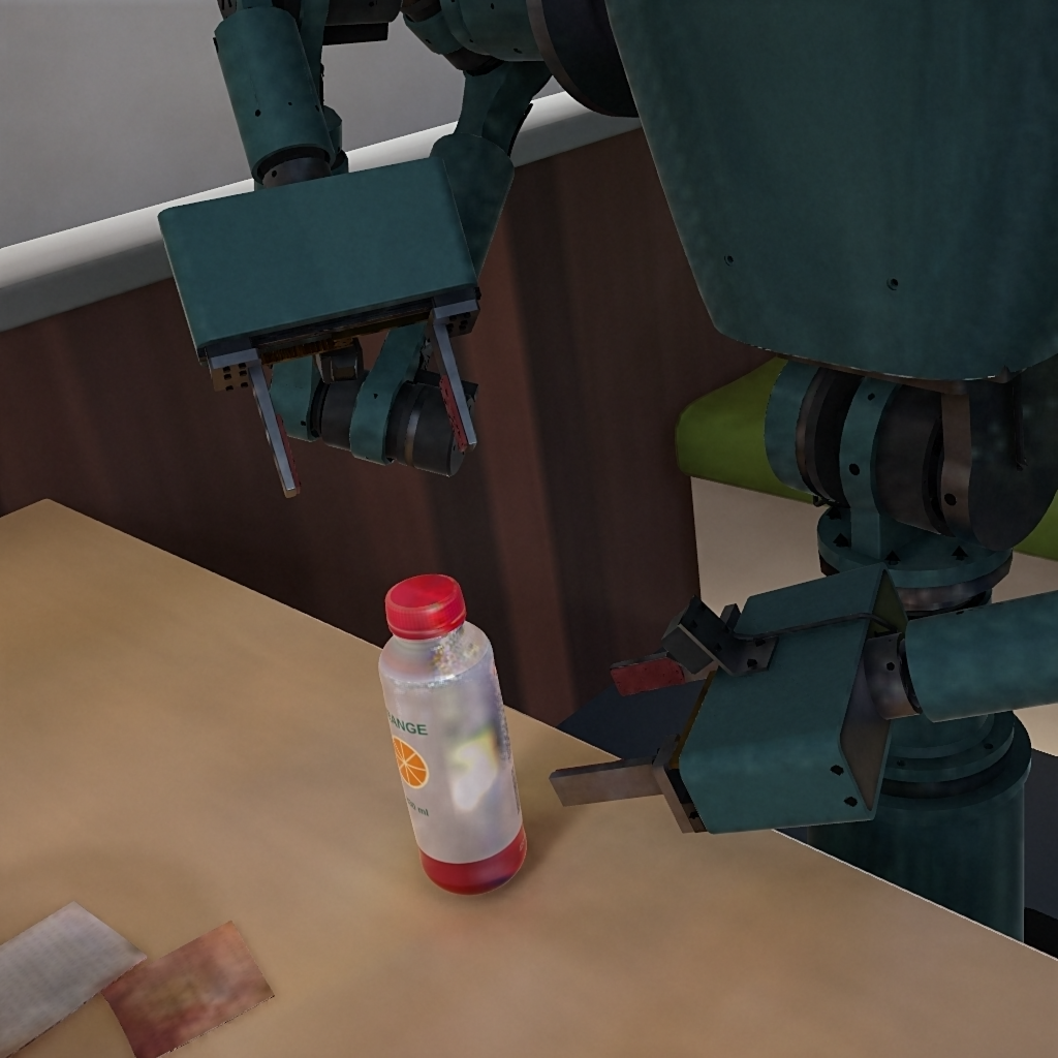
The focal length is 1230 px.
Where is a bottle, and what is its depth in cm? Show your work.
Pixel: (459, 782)
Edges: (399, 771), (511, 749)
Apparent size = √((511 − 399)² + (771 − 749)²) = 114 px
Real size ≈ 6.1 cm
Depth = focal length × real size ÷ apparent size = 1230 × 6.1 ÷ 114 = 65.8 cm
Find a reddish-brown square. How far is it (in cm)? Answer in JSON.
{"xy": [209, 997], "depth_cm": 65.8}
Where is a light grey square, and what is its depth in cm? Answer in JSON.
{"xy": [36, 1000], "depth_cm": 67.2}
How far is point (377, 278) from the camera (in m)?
0.646
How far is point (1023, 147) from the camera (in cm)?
56.2
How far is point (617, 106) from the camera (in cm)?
80.1
